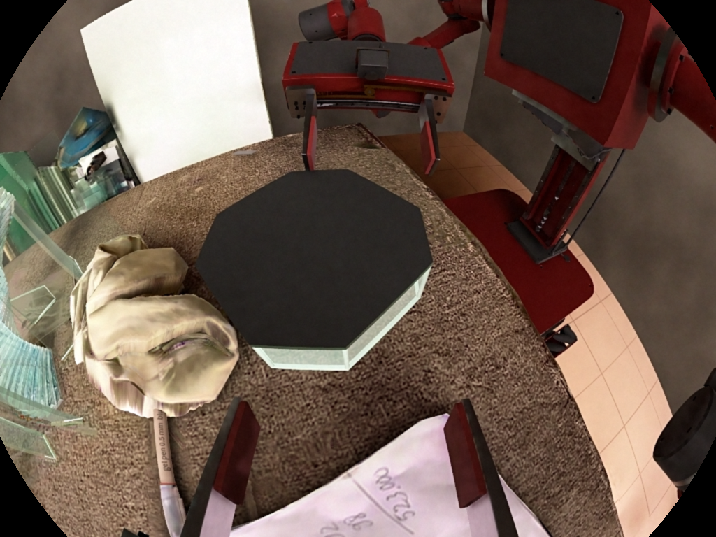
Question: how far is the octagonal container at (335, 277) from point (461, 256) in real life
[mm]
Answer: 115 millimeters

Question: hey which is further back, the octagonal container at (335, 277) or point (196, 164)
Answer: point (196, 164)

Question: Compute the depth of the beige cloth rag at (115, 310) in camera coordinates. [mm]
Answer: 102 millimeters

